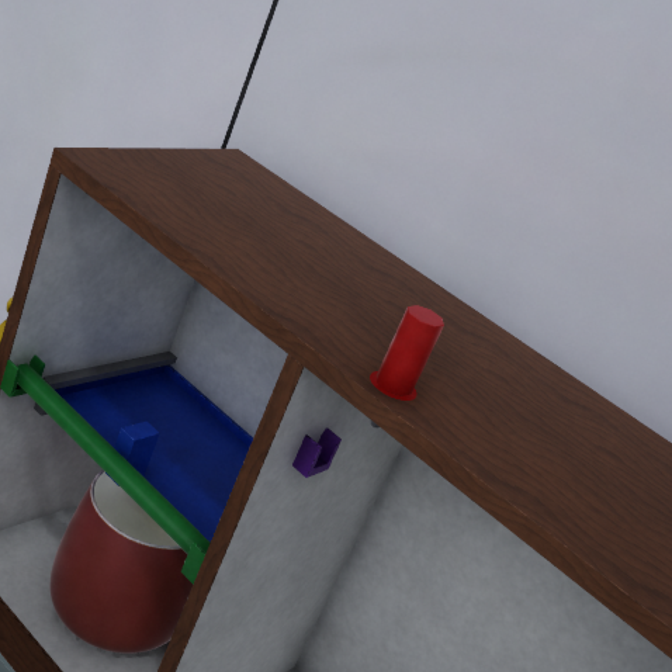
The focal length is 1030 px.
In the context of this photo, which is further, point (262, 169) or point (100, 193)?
point (262, 169)

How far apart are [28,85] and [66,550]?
0.363m

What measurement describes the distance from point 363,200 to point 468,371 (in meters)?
0.194

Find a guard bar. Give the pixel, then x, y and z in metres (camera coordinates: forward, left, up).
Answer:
[190,534], at (0.525, 0.074, -0.101)

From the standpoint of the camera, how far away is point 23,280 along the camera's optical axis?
571 mm

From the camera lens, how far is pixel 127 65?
2.368 ft

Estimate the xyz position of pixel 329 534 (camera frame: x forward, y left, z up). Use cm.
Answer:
(58.9, 0.4, -11.3)

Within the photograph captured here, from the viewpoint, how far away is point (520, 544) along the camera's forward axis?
557 millimetres

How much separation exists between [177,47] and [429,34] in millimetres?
188

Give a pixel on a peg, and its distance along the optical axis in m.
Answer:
[412, 352], 0.433 m

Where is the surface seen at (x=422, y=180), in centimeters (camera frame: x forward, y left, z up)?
(62.6, -5.3, 9.5)

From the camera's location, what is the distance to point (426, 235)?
63.2cm

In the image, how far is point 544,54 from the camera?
57.4cm

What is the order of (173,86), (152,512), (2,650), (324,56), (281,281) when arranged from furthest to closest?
(173,86), (324,56), (2,650), (152,512), (281,281)

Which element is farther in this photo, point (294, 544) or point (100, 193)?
point (294, 544)

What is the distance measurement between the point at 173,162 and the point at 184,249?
0.375ft

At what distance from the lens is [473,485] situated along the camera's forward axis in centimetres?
41.0

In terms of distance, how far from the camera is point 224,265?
0.492 metres

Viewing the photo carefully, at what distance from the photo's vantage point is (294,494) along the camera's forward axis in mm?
523
